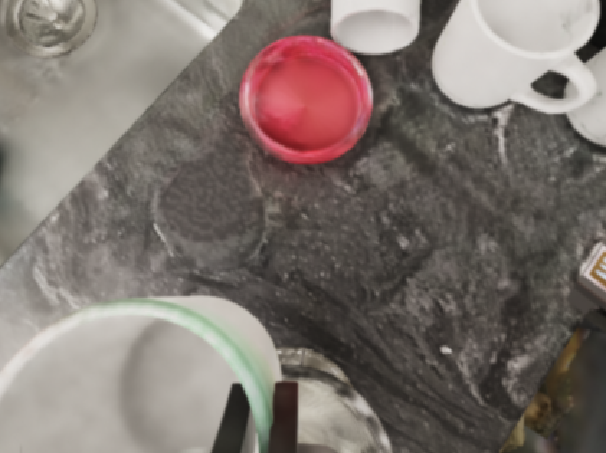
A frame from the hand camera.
Measured across, the round red dish near (290, 81) comes to 101 millimeters.
Straight-line distance, the white mug near (482, 53) to the round red dish near (290, 81): 143 millimeters.
Of the round red dish near (290, 81) and the white mug near (482, 53), the shallower in depth is the white mug.
